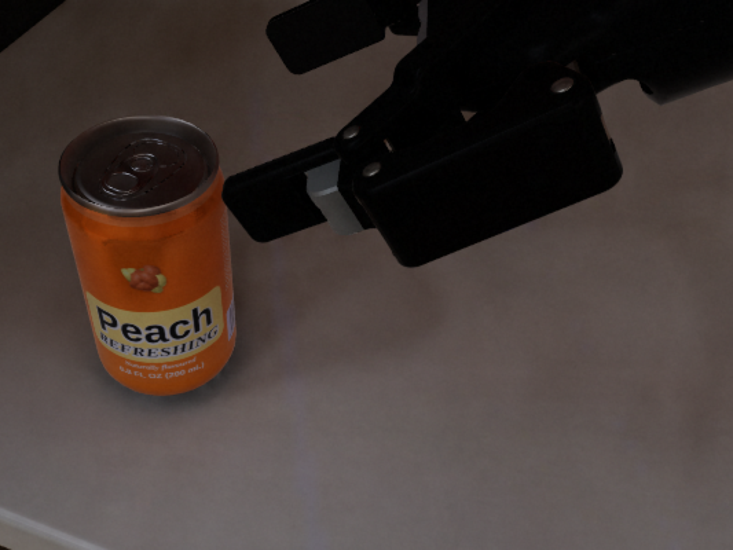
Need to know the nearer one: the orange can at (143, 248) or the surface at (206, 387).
Looks like the orange can at (143, 248).
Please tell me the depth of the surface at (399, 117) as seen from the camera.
22.3 cm, roughly.
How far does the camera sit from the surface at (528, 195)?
That's 20.6 cm.
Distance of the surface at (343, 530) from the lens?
That's 31.9 cm.
